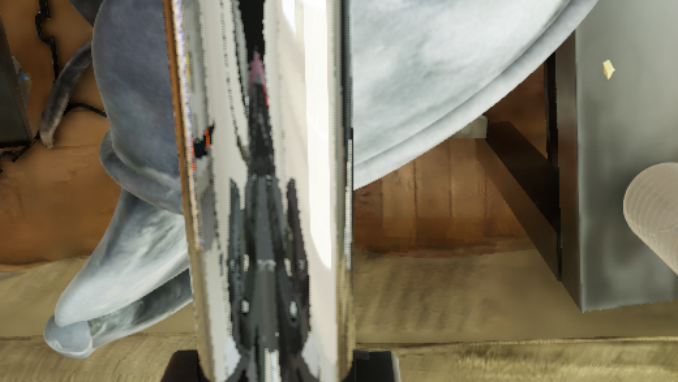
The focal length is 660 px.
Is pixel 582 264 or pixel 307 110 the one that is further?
pixel 582 264

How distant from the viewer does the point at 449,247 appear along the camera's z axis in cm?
101.0

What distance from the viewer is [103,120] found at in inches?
37.45

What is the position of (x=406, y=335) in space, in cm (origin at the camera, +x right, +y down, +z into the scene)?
(7.5, 16.1, 73.5)

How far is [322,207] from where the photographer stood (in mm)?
73

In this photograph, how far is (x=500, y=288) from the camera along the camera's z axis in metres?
0.857

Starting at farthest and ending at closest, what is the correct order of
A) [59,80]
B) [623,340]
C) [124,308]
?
1. [59,80]
2. [623,340]
3. [124,308]

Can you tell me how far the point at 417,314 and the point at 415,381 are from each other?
0.503 feet

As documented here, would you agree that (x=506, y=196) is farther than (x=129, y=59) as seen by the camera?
Yes

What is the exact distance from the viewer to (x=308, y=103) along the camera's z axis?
6.8 centimetres

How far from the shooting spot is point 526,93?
3.060 ft

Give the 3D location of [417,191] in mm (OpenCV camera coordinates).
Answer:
(117, 0, 981)

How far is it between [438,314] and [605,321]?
0.190m

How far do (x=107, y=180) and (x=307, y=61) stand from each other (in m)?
0.974

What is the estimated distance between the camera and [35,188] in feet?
3.232

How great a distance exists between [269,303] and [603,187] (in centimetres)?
48.4

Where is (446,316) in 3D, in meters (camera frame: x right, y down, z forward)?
(0.127, 0.148, 0.781)

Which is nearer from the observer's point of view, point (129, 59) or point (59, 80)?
point (129, 59)

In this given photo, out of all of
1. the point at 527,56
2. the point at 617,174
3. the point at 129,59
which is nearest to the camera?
the point at 129,59

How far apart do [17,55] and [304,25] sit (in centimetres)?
97.8

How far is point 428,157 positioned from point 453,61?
2.560 ft

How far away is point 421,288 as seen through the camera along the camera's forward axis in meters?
0.864

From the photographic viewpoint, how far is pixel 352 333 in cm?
8.4
